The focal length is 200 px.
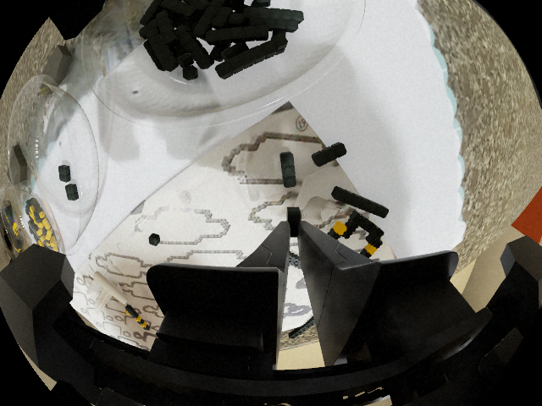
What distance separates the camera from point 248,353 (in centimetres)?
3.4

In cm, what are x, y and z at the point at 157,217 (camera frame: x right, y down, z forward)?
(-9.4, 1.2, 14.7)

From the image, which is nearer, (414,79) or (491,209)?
(414,79)

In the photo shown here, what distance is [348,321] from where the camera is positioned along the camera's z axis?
0.045 metres

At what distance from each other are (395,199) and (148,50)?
0.735ft

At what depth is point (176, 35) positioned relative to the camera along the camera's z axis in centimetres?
8.5

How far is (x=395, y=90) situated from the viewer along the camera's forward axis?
114 millimetres

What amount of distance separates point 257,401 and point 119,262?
8.65 inches

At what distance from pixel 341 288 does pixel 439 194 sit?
17.9 centimetres

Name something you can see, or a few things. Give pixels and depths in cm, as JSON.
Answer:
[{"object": "long black block", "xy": [294, 19], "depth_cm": 8.8}, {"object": "clear bowl", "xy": [53, 222], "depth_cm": 12.7}]

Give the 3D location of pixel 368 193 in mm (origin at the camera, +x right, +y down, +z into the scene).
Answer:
(78, -8, 146)

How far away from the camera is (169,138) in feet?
0.414

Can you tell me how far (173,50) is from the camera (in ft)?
0.305

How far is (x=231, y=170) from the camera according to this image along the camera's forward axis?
134 mm

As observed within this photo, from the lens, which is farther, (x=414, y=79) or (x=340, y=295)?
(x=414, y=79)

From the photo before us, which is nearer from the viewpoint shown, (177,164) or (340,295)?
(340,295)

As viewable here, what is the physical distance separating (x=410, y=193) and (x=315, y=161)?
0.098 m

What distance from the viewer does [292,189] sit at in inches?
5.53
